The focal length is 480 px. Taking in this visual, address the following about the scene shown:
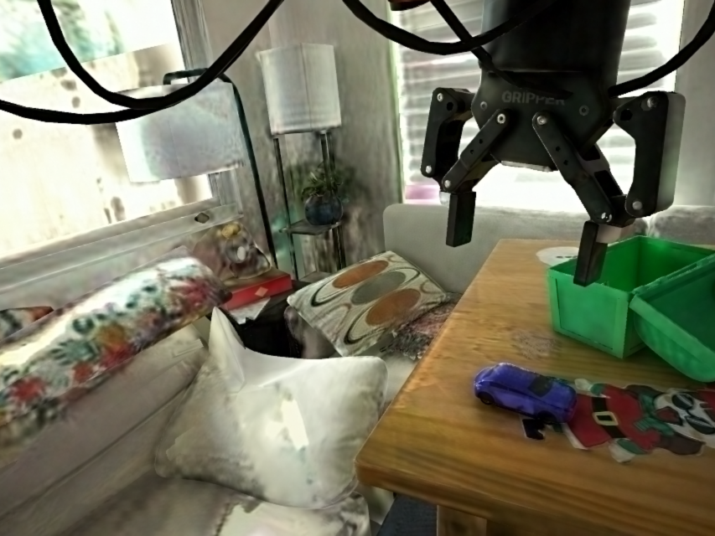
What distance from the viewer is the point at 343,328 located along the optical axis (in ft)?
4.537

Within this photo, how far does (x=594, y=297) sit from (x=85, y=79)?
37.6cm

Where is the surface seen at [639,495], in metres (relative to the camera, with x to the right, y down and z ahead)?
(0.154, 0.124, 0.259)

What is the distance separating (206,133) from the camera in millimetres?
1359

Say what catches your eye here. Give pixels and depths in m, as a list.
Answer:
- shelf lamp (295, 77): 1.821 m
- potted plant (315, 213): 2.060 m
- arc lamp (180, 133): 1.325 m
- toy car (532, 394): 0.322 m
- patterned cushion (359, 295): 1.460 m
- papers (241, 314): 1.560 m

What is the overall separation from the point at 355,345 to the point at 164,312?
0.524 m

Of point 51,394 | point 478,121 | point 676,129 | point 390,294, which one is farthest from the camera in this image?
point 390,294

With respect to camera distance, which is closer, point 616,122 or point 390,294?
point 616,122

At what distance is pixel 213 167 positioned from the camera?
1.391m

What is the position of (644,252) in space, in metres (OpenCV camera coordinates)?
(0.288, -0.015, 0.475)

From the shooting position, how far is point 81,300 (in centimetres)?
120.4

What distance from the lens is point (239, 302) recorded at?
1619 millimetres

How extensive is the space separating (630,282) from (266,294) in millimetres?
1339

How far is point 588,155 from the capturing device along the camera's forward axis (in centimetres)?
27.2

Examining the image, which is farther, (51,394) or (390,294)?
(390,294)

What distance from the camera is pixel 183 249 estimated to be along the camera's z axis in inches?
57.06

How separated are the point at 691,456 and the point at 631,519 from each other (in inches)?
2.69

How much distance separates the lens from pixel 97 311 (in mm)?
1177
